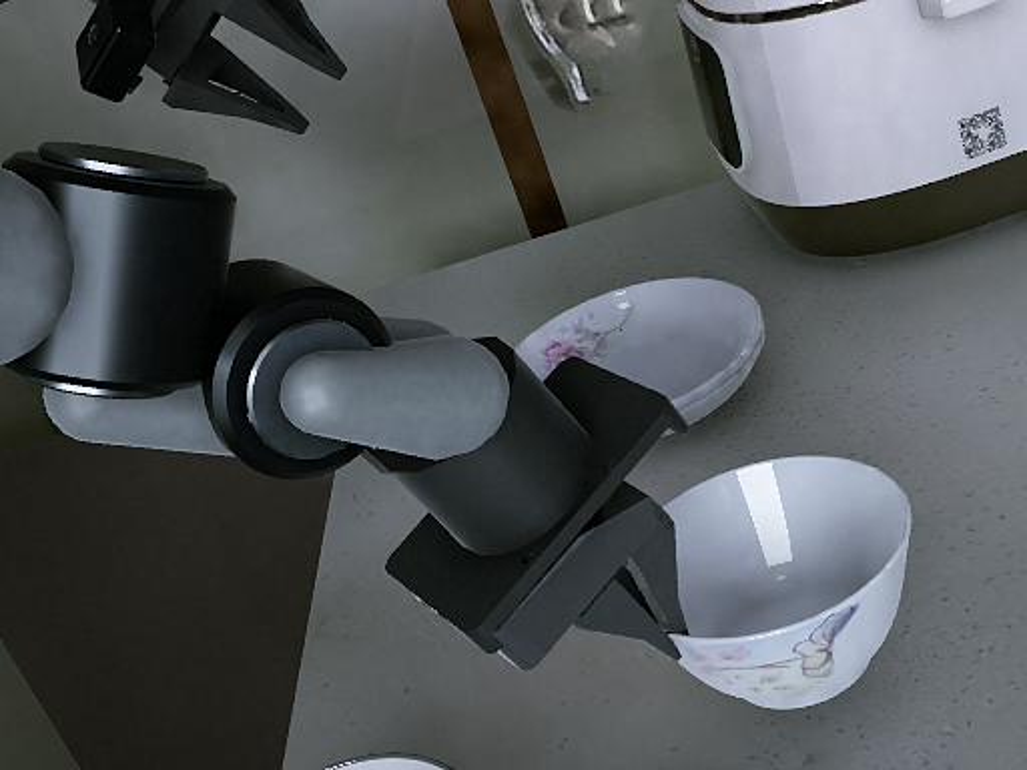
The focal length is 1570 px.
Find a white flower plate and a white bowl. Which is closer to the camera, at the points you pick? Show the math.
White flower plate: at (695, 408), depth ~ 80.4 cm
White bowl: at (765, 574), depth ~ 64.7 cm
Compare the depths: 64.7 < 80.4
Answer: white bowl
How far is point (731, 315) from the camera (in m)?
0.884
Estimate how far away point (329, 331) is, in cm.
44.7
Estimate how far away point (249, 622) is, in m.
1.290
